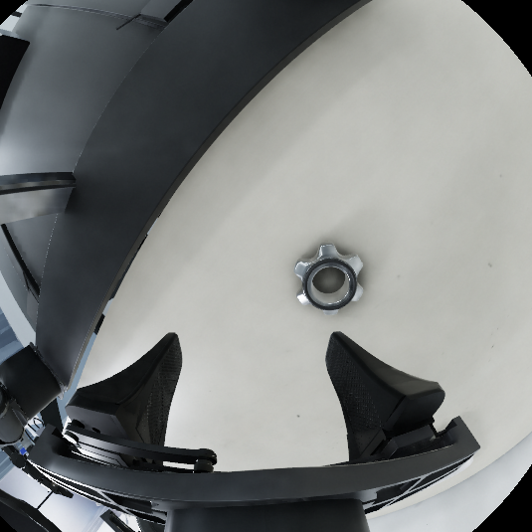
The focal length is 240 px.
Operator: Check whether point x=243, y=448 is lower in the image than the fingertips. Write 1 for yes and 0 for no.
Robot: 1.
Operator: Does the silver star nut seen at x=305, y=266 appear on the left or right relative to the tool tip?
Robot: Hmm, right.
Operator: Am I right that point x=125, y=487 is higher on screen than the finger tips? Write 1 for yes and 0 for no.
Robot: 0.
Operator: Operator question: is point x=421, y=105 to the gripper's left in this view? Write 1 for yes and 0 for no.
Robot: 0
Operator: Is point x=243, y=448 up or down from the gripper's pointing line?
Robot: Go down.
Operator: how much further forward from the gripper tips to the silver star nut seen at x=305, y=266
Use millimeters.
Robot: Approximately 45 millimeters.
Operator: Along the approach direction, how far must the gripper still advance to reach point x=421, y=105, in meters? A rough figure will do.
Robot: 0.04 meters along the approach axis.
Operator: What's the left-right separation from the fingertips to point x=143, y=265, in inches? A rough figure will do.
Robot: Looks like 4 inches left.
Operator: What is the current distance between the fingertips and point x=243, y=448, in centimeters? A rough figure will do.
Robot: Point x=243, y=448 is 24 centimeters away.
